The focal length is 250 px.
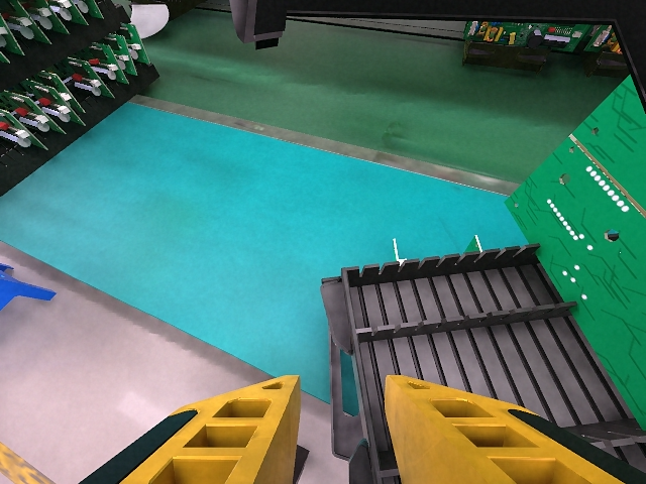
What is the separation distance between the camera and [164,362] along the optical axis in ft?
2.943

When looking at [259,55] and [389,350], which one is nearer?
[389,350]

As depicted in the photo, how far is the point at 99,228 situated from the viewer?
333mm

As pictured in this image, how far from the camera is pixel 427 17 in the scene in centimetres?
1.5

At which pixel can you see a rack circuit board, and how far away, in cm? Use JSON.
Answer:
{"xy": [20, 136], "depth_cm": 35.2}

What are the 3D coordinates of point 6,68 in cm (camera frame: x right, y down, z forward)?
(-44.5, -24.5, 35.3)

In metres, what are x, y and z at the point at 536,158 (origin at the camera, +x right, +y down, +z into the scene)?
(0.318, -0.124, 0.375)

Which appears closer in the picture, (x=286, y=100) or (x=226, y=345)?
(x=226, y=345)

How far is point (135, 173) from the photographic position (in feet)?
1.253

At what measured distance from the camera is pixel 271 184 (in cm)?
35.9

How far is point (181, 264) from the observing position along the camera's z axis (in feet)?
0.984

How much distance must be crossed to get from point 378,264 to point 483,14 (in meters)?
0.149

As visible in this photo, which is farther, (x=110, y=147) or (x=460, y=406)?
(x=110, y=147)

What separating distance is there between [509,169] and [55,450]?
140.3 centimetres

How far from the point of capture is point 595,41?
0.451 m

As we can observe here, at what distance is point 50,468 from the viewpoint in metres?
0.762

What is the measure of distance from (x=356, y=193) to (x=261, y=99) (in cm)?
30.2

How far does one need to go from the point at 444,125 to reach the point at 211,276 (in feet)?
1.408
